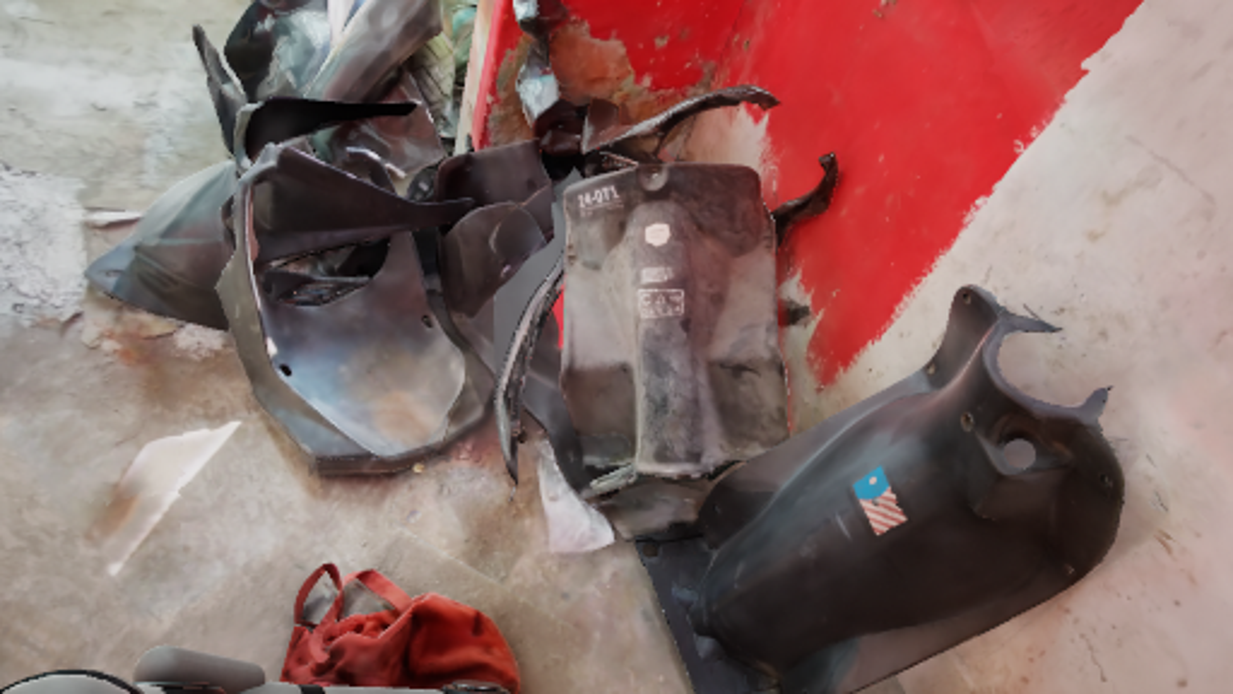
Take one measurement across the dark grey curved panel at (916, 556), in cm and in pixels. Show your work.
Physical span ≈ 31.5 cm
Edge pixels: (816, 424), (977, 635)
Span in the image = √((977 − 816)² + (635 − 424)²) = 265 px
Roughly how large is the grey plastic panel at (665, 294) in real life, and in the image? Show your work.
Physical span ≈ 42.3 cm
Edge pixels: (655, 164), (681, 479)
Span in the image = √((681 − 655)² + (479 − 164)²) = 316 px
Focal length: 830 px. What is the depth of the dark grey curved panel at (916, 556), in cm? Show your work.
Depth = focal length × physical span ÷ span in the image = 830 × 31.5 ÷ 265 = 98.7 cm
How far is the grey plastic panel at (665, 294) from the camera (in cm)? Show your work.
Depth = focal length × physical span ÷ span in the image = 830 × 42.3 ÷ 316 = 111.1 cm
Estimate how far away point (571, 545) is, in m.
1.156
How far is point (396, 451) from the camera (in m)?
1.133
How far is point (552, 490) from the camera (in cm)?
119.8
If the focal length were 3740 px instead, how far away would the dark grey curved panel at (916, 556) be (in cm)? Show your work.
Depth = focal length × physical span ÷ span in the image = 3740 × 31.5 ÷ 265 = 444.6 cm
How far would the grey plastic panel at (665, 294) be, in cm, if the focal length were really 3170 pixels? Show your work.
Depth = focal length × physical span ÷ span in the image = 3170 × 42.3 ÷ 316 = 424.3 cm
